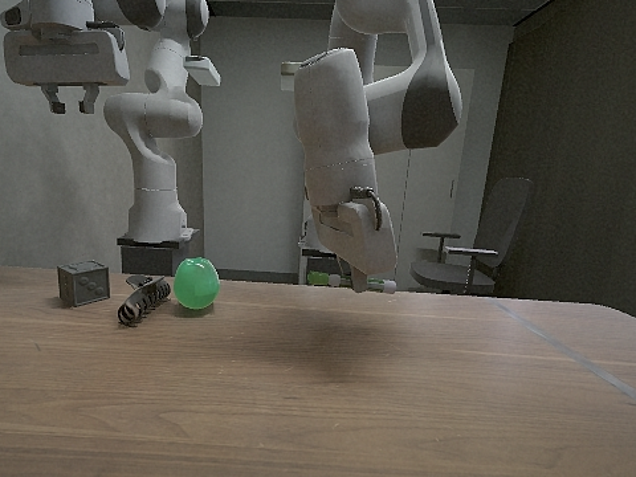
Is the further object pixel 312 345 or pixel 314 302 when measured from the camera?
pixel 314 302

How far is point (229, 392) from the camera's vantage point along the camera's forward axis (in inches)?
12.10

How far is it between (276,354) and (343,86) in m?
0.316

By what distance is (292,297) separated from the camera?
0.568 meters

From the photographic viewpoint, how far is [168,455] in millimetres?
232

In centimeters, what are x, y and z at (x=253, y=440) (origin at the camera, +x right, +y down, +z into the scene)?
(-5.3, 16.2, 25.6)

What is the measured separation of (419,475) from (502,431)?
0.104 m

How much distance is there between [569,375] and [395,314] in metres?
0.210

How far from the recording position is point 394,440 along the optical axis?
0.910ft

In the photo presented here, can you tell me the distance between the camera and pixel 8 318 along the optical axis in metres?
0.393

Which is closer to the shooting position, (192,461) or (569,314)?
(192,461)

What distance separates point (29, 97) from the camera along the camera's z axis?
991 mm

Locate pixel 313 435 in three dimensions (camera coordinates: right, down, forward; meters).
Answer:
(-0.006, 0.162, 0.271)

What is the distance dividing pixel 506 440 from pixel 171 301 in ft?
1.475

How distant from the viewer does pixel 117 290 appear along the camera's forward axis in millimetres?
521

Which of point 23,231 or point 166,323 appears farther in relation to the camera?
point 23,231

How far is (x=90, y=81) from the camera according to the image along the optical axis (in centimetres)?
48.5
